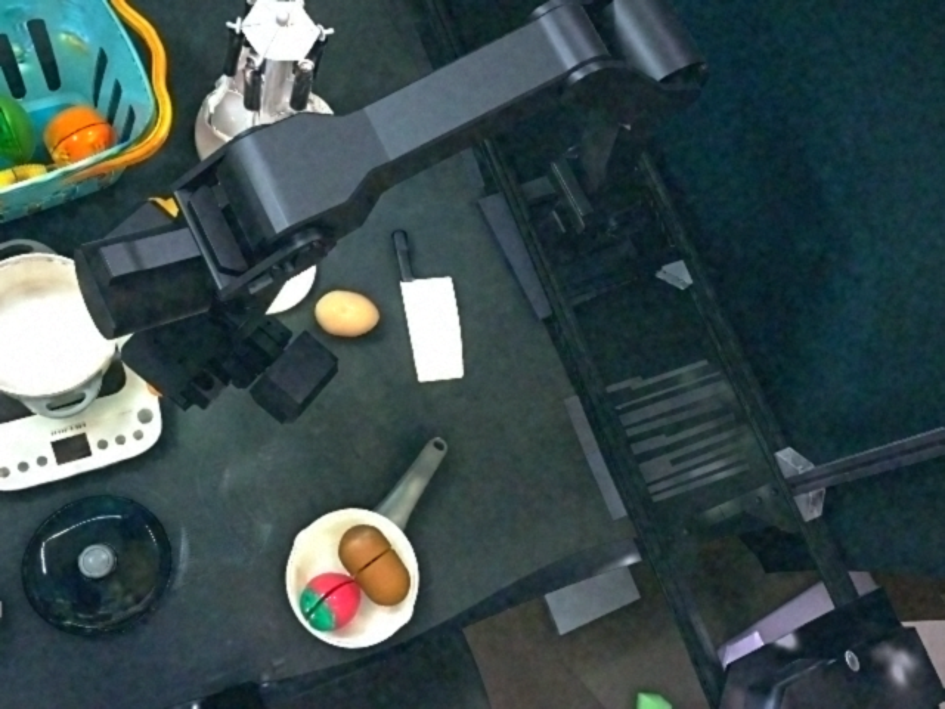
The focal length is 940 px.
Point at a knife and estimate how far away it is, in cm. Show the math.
Pixel: (439, 336)
Edge pixels: (404, 308), (454, 298)
Apparent span = √((454 - 404)² + (308 - 298)²) = 51 px
True span ≈ 5.2 cm
Depth = focal length × true span / apparent span = 940 × 5.2 / 51 = 95.8 cm
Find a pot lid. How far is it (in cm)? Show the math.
Pixel: (130, 560)
Edge pixels: (48, 517), (146, 615)
Apparent span = √((146 - 48)² + (615 - 517)²) = 139 px
True span ≈ 11.5 cm
Depth = focal length × true span / apparent span = 940 × 11.5 / 139 = 77.8 cm
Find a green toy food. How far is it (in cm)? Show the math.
Pixel: (24, 142)
Edge pixels: (8, 96), (32, 154)
Apparent span = √((32 - 8)² + (154 - 96)²) = 63 px
True span ≈ 5.2 cm
Depth = focal length × true span / apparent span = 940 × 5.2 / 63 = 77.6 cm
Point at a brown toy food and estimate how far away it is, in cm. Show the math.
Pixel: (380, 581)
Edge pixels: (372, 562), (401, 601)
Apparent span = √((401 - 372)² + (601 - 562)²) = 49 px
True span ≈ 4.3 cm
Depth = focal length × true span / apparent span = 940 × 4.3 / 49 = 82.5 cm
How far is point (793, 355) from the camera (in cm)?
99.5
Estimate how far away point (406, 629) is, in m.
0.832
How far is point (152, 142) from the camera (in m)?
0.767
